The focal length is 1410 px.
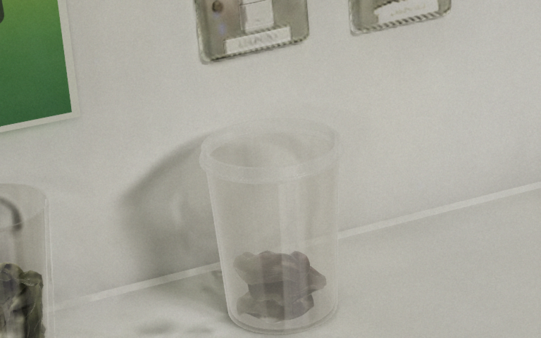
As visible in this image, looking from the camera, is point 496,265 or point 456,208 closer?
point 496,265

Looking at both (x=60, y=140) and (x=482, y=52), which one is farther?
(x=482, y=52)

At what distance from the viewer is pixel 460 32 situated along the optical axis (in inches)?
43.94

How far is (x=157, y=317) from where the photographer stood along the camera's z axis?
3.357 ft

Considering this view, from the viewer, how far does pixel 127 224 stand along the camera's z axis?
1.050m

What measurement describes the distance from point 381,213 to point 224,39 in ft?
0.704

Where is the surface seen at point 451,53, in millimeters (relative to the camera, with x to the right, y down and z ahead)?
(144, -92, 1119)

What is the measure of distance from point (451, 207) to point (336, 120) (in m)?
0.139

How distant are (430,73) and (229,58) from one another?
17.5 cm

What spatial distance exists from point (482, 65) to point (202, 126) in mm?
243

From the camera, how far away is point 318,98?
3.550 feet

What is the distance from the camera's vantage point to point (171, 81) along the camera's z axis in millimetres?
1027

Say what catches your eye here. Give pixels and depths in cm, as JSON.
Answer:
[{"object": "clear plastic tub", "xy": [256, 170], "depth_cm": 93.0}]

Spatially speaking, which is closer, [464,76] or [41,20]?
[41,20]

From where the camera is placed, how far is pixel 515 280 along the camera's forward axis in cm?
104.0

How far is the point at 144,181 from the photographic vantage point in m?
1.044

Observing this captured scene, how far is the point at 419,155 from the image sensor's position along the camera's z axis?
1.138m

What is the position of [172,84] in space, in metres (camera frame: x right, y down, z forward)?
(-0.072, -0.062, 1.028)
